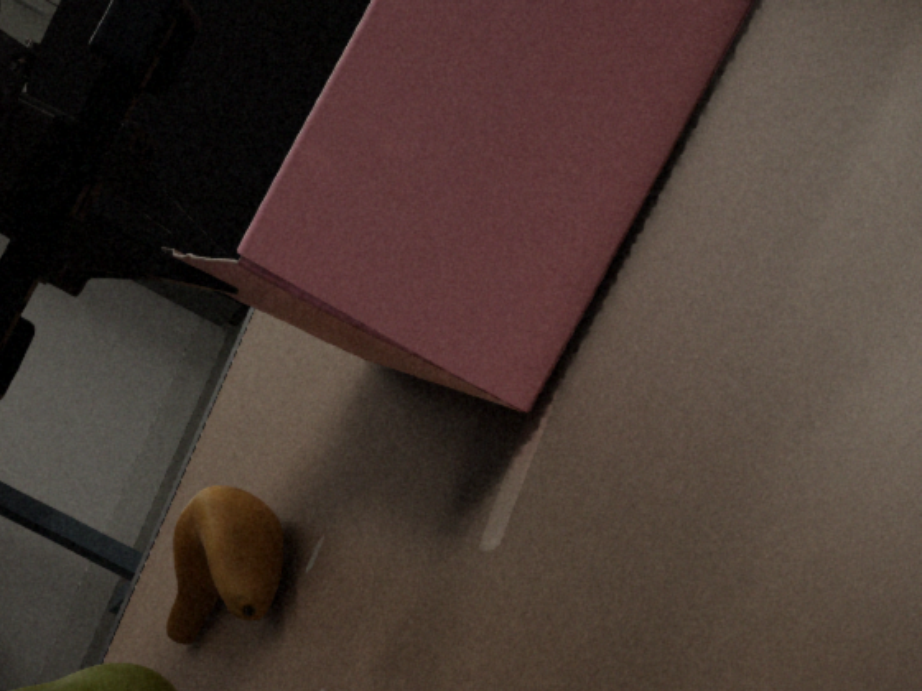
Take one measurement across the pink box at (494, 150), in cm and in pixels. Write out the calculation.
Actual size: about 11.7 cm
Edges: (337, 64), (632, 225)
Size in the image = sqrt((632 - 337)^2 + (225 - 64)^2) = 336 px
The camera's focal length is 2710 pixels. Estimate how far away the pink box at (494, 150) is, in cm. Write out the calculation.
Distance = focal length * actual size / size in the image = 2710 * 11.7 / 336 = 94.4 cm
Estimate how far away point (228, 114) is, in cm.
229.8
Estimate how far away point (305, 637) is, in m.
1.105
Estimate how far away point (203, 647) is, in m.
1.286
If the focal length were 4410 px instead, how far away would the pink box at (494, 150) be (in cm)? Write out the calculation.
Distance = focal length * actual size / size in the image = 4410 * 11.7 / 336 = 153.6 cm
